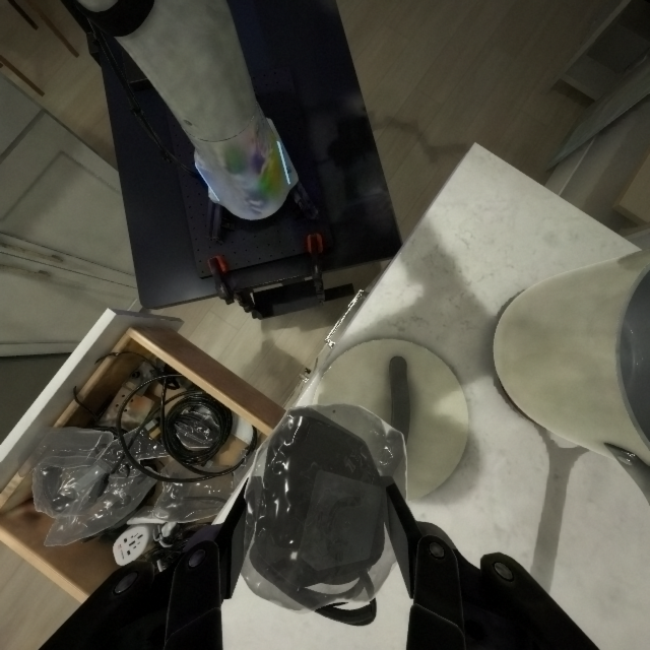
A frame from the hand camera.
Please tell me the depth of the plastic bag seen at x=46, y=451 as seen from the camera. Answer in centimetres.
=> 32.4 cm
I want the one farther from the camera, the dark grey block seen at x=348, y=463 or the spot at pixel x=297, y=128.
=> the spot at pixel x=297, y=128
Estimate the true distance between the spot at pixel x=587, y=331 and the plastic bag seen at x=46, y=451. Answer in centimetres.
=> 73.8 cm
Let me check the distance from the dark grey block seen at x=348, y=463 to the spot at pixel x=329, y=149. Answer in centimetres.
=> 59.3 cm
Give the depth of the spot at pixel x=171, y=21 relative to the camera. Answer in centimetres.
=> 15.7 cm
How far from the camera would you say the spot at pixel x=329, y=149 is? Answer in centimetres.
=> 44.2 cm
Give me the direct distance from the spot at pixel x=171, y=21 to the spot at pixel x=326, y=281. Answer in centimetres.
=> 107.3 cm
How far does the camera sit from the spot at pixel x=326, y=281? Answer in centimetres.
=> 122.1 cm
